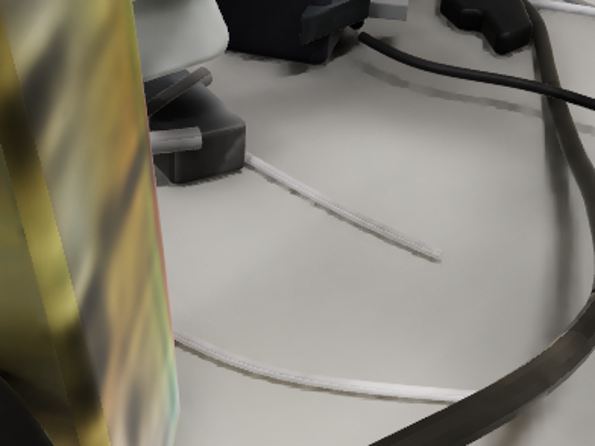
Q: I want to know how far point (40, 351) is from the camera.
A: Point (40, 351) has a depth from the camera of 11.9cm.
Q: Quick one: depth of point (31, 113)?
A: The photo places point (31, 113) at a depth of 10.4cm.
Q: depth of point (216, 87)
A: In camera coordinates, point (216, 87) has a depth of 31.1cm.
